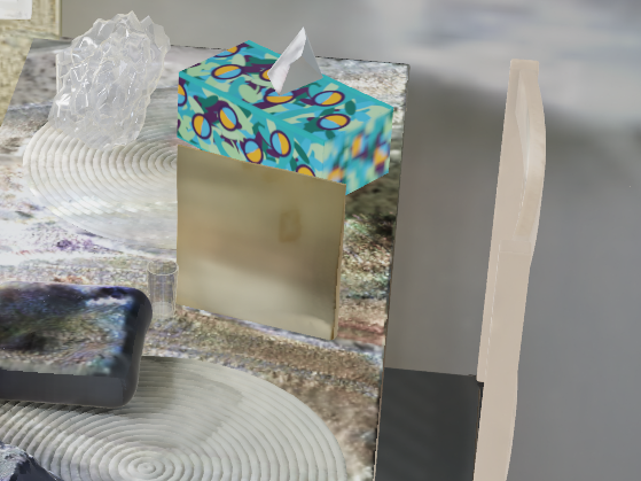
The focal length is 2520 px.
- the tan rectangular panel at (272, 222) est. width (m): 0.17
